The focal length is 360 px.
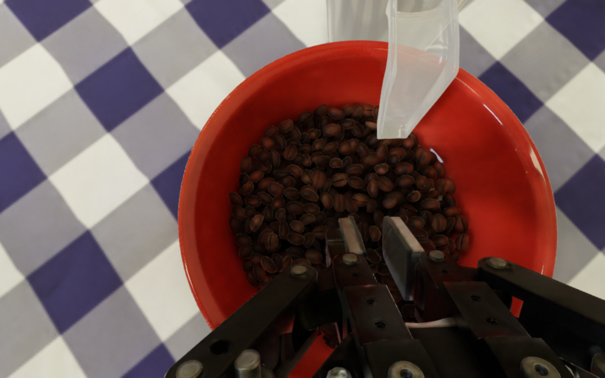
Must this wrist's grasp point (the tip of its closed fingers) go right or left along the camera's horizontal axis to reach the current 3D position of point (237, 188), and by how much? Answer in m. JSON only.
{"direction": "left", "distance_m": 0.065}

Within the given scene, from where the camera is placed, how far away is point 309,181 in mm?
193

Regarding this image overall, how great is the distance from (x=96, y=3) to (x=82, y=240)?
156 mm

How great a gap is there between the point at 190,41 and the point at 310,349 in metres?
0.198

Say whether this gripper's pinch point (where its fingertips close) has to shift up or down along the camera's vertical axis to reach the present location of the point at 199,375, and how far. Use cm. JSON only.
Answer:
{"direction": "down", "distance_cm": 1.9}

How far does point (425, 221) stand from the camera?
0.628 ft

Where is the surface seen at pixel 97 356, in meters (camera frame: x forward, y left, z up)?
(0.196, 0.112, -0.092)

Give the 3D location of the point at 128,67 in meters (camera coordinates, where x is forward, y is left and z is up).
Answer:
(0.229, 0.111, 0.078)

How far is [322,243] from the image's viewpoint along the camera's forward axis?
200 mm

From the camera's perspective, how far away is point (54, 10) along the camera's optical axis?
237 millimetres

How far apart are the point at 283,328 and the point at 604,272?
20.4 centimetres

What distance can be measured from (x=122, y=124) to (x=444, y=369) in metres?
0.217

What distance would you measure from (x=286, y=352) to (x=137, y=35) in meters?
0.220

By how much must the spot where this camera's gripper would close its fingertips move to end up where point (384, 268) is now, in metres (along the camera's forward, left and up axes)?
(0.012, -0.011, -0.018)

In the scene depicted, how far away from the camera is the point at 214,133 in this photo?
163mm

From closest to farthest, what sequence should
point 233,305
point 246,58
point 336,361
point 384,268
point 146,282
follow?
point 336,361
point 233,305
point 384,268
point 146,282
point 246,58

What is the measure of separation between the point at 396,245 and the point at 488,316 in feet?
0.190

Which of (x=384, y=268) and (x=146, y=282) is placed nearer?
(x=384, y=268)

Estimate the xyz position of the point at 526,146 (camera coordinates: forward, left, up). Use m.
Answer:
(0.160, -0.100, 0.019)

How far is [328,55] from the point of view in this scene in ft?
0.558

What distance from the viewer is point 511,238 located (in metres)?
0.168

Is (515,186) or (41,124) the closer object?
(515,186)

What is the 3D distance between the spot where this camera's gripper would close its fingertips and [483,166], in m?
0.071

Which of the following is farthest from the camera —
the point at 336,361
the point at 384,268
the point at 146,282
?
the point at 146,282

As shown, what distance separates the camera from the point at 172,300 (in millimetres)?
202

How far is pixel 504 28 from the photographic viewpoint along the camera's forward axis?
0.233 m
